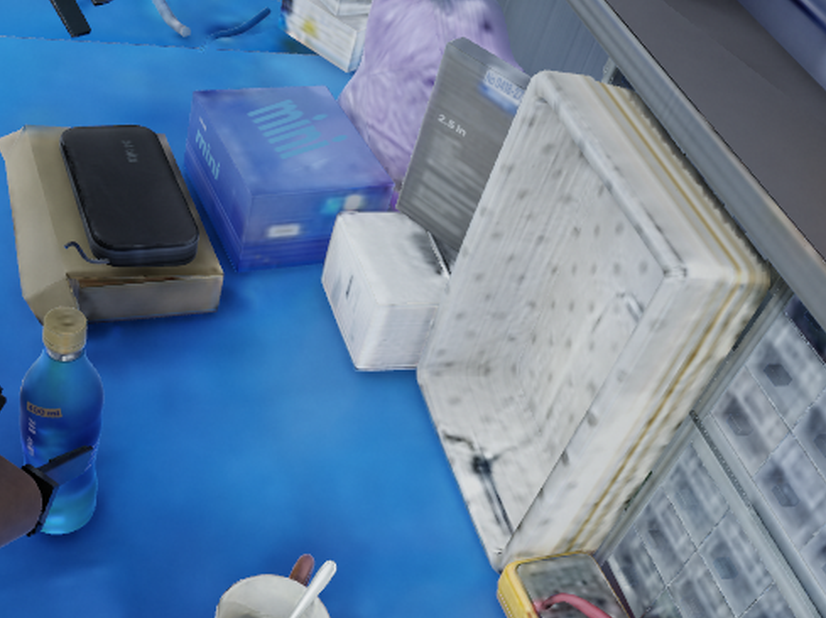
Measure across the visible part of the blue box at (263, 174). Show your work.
Physical size ~ 19.0 cm
Edges: (202, 205), (356, 128)
Size in pixels = sqrt((356 - 202)**2 + (205 - 128)**2) = 172 px
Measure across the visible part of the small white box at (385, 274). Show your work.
Physical size ~ 16.5 cm
Edges: (385, 213), (385, 369)
Size in pixels = 369 - 213 = 156 px
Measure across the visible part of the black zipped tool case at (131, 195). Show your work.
Physical size ~ 10.8 cm
Edges: (74, 199), (182, 193)
Size in pixels = sqrt((182 - 74)**2 + (199 - 193)**2) = 108 px
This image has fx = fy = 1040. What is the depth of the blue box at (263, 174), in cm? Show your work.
Depth = focal length * physical size / size in pixels = 1040 * 19.0 / 172 = 114.9 cm
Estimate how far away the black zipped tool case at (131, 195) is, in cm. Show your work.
Depth = focal length * physical size / size in pixels = 1040 * 10.8 / 108 = 104.0 cm
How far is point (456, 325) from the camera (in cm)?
98.9
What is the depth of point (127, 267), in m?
0.997
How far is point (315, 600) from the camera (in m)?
0.738
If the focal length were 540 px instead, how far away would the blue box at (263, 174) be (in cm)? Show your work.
Depth = focal length * physical size / size in pixels = 540 * 19.0 / 172 = 59.7 cm
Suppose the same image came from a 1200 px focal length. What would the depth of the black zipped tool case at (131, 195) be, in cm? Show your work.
Depth = focal length * physical size / size in pixels = 1200 * 10.8 / 108 = 120.0 cm
